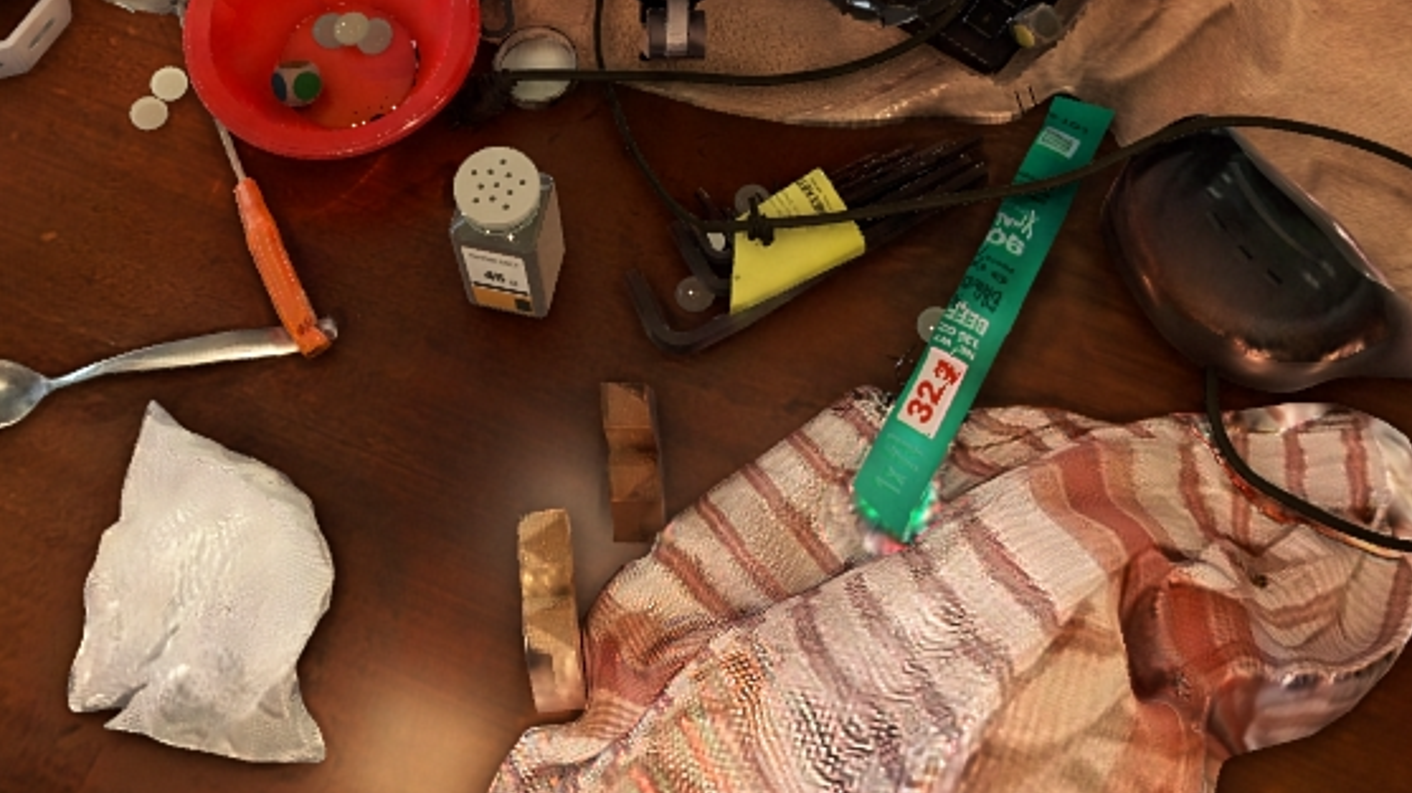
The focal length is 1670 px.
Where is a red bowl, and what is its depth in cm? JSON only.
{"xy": [249, 1], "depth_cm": 87.5}
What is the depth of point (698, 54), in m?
0.769
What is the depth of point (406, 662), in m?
0.762
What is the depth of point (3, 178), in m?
0.867
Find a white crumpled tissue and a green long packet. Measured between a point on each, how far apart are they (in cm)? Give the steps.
White crumpled tissue: at (196, 599), depth ≈ 75.6 cm
Green long packet: at (1022, 234), depth ≈ 81.7 cm
Offset across the image ≈ 42.1 cm
Depth offset = 81.7 - 75.6 = 6.1 cm
Distance = √(offset across the image² + depth offset²) = √(42.1² + 6.1²) = 42.5 cm
